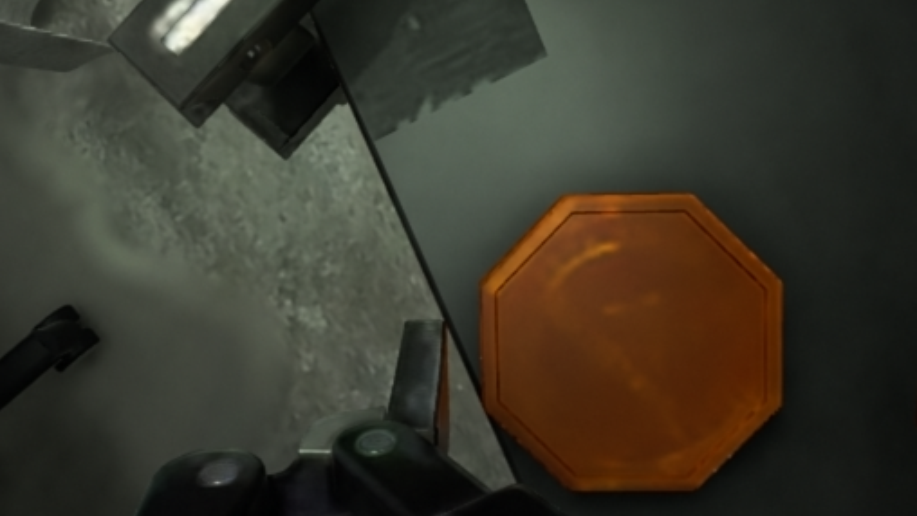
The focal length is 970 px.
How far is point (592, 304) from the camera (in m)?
0.20
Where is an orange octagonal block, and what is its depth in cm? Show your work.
Location: (632, 316)
Edge pixels: (480, 342), (781, 342)
Size in pixels = 781 - 480 = 301 px
Real size ≈ 6.3 cm
Distance from the camera = focal length × real size / size in pixels = 970 × 6.3 / 301 = 20.3 cm
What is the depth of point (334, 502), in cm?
11.7
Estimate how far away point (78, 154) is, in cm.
103.7
